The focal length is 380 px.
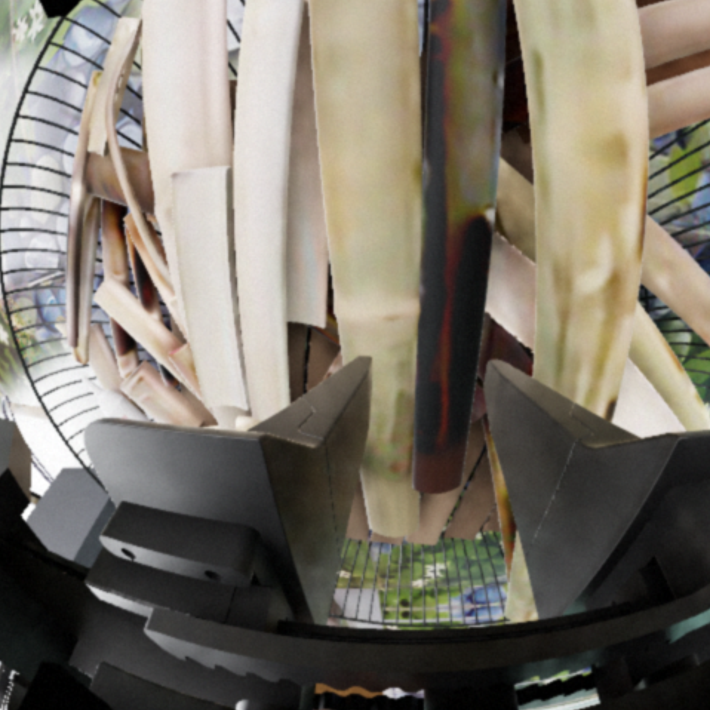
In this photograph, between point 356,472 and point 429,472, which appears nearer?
point 356,472

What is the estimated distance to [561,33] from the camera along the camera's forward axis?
66 millimetres

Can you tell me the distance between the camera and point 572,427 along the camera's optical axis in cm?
6.1

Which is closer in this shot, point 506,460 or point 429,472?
point 506,460

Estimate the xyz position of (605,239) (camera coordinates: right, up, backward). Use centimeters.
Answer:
(7.6, 3.7, -9.4)

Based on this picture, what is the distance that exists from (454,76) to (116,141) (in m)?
0.14

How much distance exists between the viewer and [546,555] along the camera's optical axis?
6.4 centimetres

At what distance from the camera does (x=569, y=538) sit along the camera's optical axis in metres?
0.06

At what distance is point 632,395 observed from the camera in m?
0.15

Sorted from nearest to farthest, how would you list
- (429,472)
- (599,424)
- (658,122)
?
(599,424) < (658,122) < (429,472)

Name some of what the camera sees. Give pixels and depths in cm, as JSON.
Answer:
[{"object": "wide green bamboo strip", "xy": [375, 119], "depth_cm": 10.0}, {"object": "long pale bamboo strip", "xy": [252, 186], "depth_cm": 11.9}, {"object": "dark bamboo strip", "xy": [452, 39], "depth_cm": 8.3}]

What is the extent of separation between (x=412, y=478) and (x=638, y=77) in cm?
21.1

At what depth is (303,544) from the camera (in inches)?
2.03

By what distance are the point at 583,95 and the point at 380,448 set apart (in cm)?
17.3

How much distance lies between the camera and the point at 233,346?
6.15 inches

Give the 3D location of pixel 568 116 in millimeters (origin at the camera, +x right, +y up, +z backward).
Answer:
(59, 69, -80)

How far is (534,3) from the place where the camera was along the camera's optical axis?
0.212 feet

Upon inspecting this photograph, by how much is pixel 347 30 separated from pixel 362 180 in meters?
0.05
